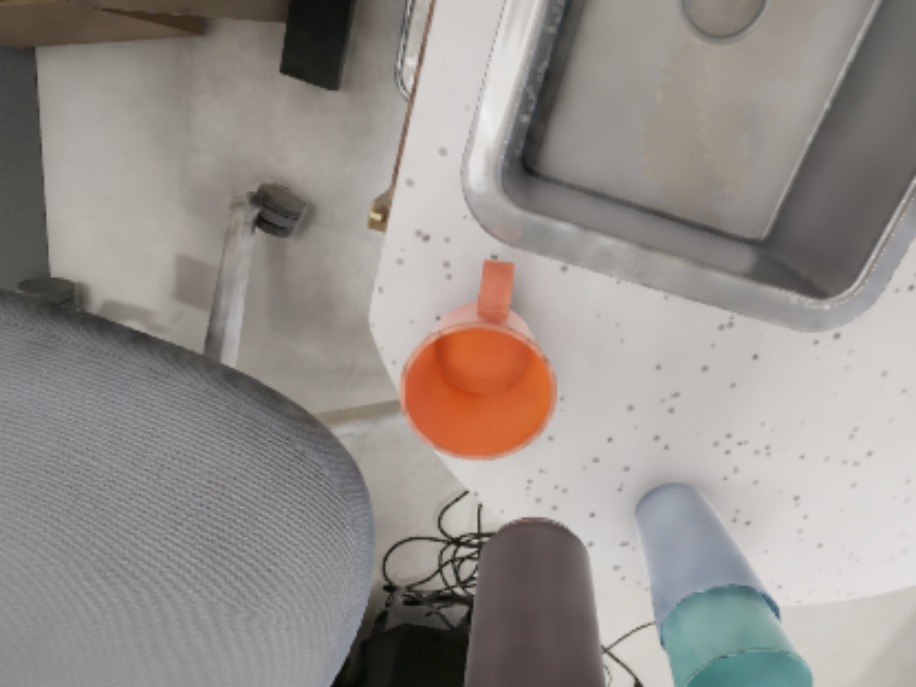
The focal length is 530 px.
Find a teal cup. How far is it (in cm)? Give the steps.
Location: (712, 639)
Edge pixels: (672, 673), (794, 646)
Size in pixels = √((794 − 672)² + (673 − 646)²) = 125 px
Real size ≈ 4.3 cm
Depth = focal length × real size ÷ size in pixels = 530 × 4.3 ÷ 125 = 18.2 cm
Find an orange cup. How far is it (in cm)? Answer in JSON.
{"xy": [503, 395], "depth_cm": 23.5}
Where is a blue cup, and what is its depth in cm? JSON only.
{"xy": [666, 538], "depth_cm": 23.5}
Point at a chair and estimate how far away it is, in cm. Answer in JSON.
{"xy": [166, 518], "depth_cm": 37.4}
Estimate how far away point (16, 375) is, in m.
0.341
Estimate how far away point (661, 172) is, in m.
0.274
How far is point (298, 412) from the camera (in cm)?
39.4
